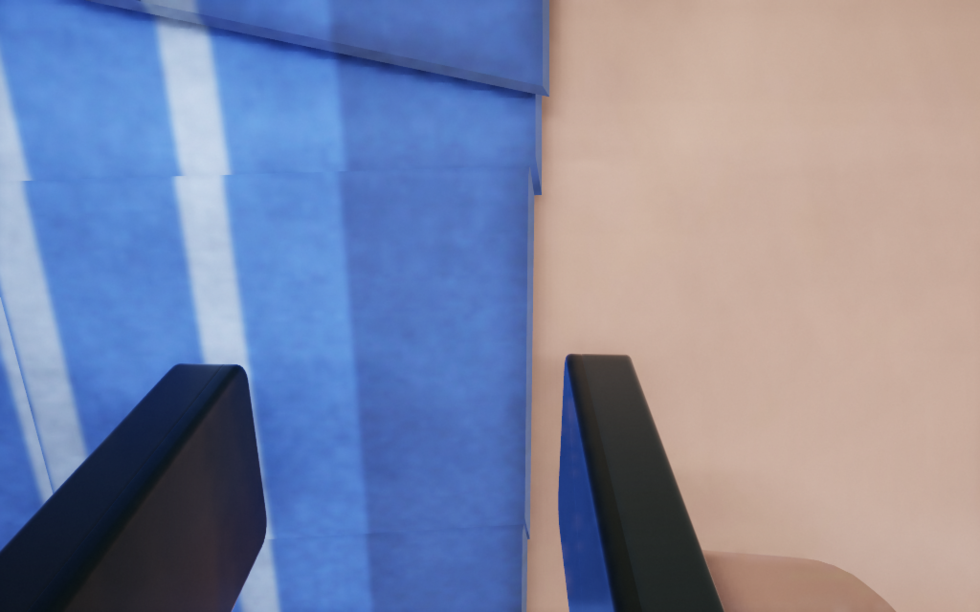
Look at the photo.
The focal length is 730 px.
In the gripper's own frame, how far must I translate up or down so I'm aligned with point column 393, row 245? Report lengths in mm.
Shift 16 millimetres up.
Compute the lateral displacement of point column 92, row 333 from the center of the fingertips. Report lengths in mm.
About 49 millimetres to the left, I think.
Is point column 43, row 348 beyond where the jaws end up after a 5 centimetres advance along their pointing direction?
No
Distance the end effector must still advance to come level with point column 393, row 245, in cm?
3.2 centimetres ahead.
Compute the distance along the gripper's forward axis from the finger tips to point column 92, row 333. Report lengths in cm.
About 2.9 centimetres along the axis.
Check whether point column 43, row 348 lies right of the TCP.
No
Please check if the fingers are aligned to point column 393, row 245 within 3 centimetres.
Yes
